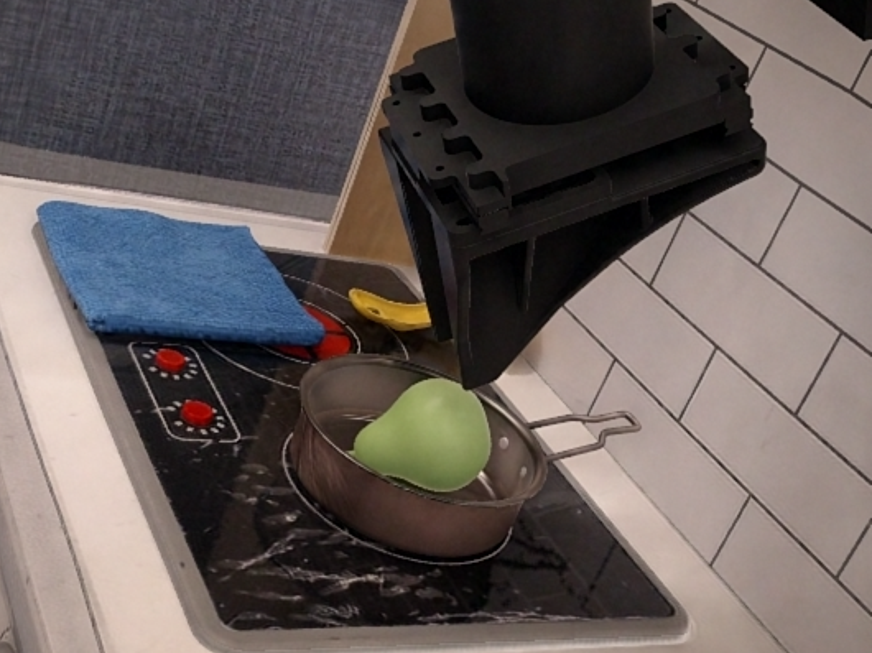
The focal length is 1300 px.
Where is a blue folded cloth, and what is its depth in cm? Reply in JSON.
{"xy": [119, 285], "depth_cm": 54.0}
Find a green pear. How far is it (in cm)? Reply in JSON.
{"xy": [449, 423], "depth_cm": 46.4}
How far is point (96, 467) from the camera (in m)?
0.443
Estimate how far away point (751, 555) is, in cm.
50.3
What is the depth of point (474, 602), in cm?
43.9
